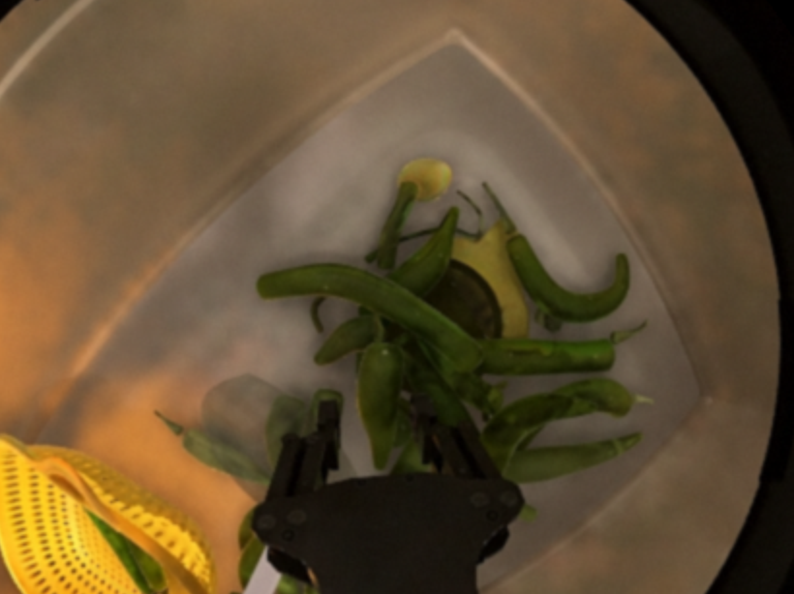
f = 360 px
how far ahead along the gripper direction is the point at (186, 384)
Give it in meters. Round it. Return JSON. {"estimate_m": 0.05}
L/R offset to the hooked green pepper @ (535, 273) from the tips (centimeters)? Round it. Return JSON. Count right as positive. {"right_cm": 9}
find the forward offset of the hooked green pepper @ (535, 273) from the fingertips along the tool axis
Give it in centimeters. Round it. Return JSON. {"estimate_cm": 4}
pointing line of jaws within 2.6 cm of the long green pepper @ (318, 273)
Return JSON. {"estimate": false}
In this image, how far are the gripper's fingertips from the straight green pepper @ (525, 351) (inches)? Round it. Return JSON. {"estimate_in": 4}
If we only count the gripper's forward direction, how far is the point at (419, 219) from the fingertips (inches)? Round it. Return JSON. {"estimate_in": 3}
